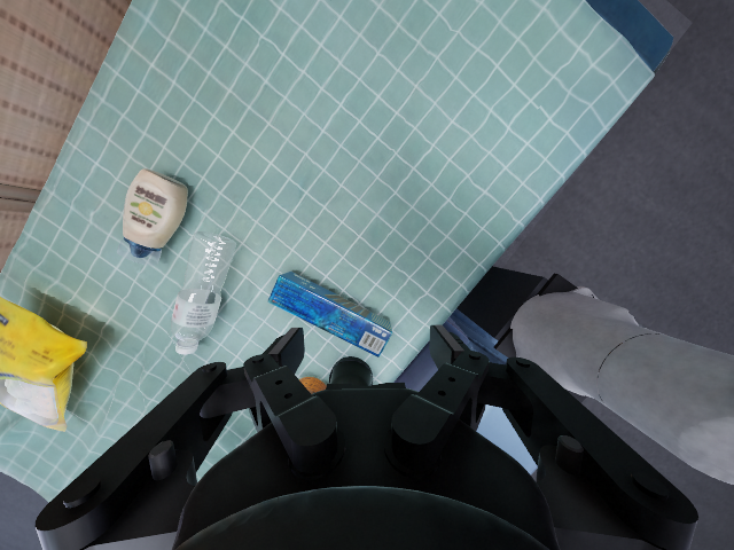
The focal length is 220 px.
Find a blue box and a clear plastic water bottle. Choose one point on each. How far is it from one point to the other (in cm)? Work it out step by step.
Blue box: pixel (379, 330), depth ≈ 35.2 cm
Clear plastic water bottle: pixel (190, 308), depth ≈ 34.3 cm
Difference in the image plane ≈ 30.2 cm
Depth difference = 35.2 − 34.3 = 0.9 cm
Distance = √(difference in the image plane² + depth difference²) = √(30.2² + 0.9²) = 30.2 cm
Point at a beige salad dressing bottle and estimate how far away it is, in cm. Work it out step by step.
Pixel: (155, 191)
Edges: (139, 243), (166, 176)
Span in the image = √((166 − 139)² + (243 − 176)²) = 72 px
Physical span ≈ 11.7 cm
Distance = focal length × physical span ÷ span in the image = 220 × 11.7 ÷ 72 = 35.8 cm
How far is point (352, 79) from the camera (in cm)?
34.1
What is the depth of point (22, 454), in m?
0.462
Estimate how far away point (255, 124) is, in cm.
35.3
